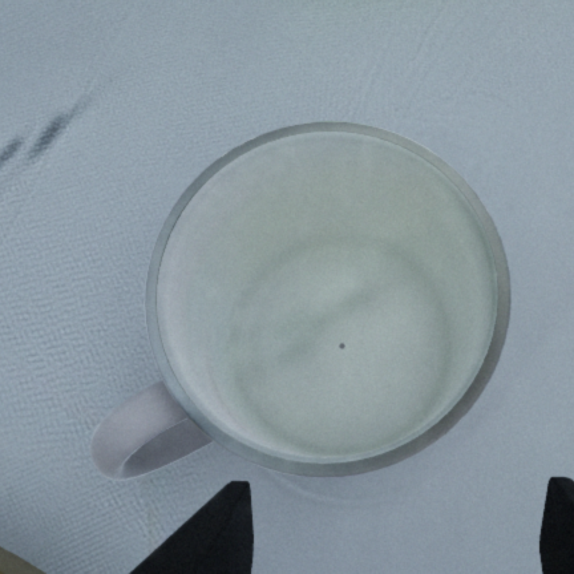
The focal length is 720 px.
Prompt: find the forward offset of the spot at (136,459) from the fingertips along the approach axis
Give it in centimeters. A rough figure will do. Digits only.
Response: 7

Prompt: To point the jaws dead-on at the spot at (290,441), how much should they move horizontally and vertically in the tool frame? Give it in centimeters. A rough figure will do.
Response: 3 to the left / 7 down

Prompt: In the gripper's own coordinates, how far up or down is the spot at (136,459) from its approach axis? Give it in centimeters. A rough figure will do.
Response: 5 down

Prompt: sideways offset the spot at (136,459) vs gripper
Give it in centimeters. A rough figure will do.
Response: 7 to the left

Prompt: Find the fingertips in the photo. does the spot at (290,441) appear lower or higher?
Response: higher

